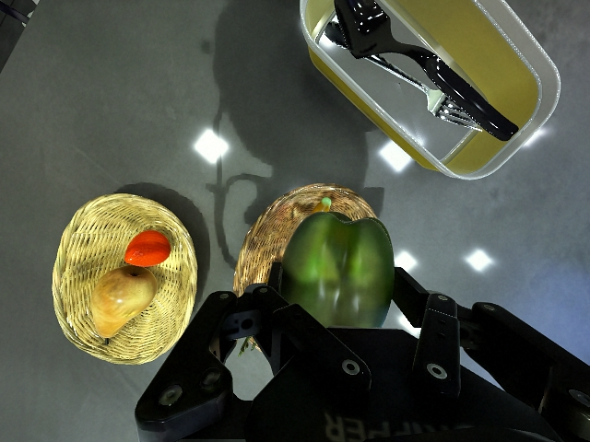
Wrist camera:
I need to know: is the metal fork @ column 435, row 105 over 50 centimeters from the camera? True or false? False.
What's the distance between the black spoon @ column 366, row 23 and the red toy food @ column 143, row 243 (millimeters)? Close to 351 millimeters.
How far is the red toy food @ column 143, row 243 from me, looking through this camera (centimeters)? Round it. It's about 26 centimeters away.
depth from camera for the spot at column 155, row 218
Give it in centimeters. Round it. It's 29 centimeters away.
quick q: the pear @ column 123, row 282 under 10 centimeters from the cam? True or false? False.
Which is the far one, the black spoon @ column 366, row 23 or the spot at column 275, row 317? The black spoon @ column 366, row 23 is further.
